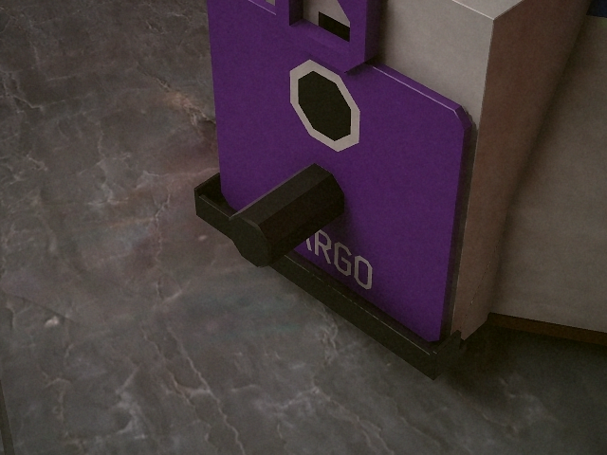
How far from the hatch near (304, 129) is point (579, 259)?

Estimated: 113 mm.

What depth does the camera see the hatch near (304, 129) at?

I'd estimate 411 mm.

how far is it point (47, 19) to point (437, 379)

About 334 mm, straight-line.

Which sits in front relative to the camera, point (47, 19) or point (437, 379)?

Point (437, 379) is closer.

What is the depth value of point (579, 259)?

It's 408 mm away.

